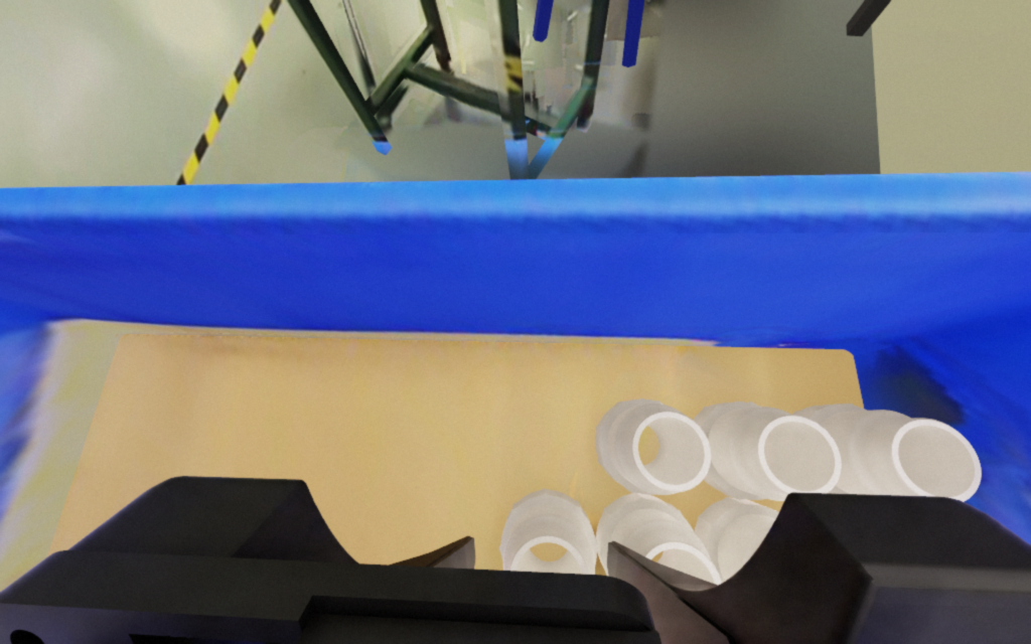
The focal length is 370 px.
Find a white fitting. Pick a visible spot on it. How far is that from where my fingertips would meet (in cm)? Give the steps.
Where the fingertips would meet: at (540, 548), depth ≈ 13.9 cm
White fitting: at (535, 524), depth ≈ 15.1 cm
Forward = object depth − fingertip depth = 15.1 − 13.9 = 1.2 cm
Right of the fingertips ≈ -0.1 cm
Down from the fingertips ≈ -0.3 cm
Distance = √(forward² + right² + down²) = √(1.2² + (-0.1)² + (-0.3)²) = 1.2 cm
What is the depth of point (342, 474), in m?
0.20
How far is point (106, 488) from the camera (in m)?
0.21
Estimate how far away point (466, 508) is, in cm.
19.3
